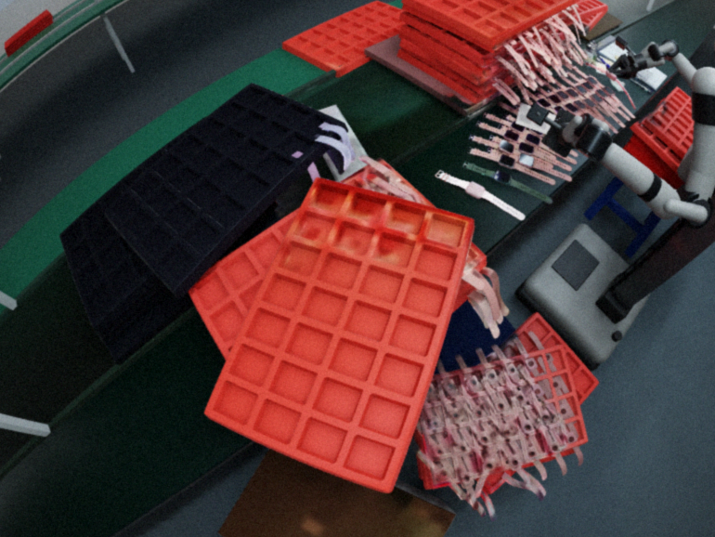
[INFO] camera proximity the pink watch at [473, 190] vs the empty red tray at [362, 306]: empty red tray
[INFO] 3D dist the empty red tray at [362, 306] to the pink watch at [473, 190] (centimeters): 45
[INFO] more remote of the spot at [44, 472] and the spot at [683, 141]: spot at [683, 141]
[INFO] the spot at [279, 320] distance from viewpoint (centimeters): 65
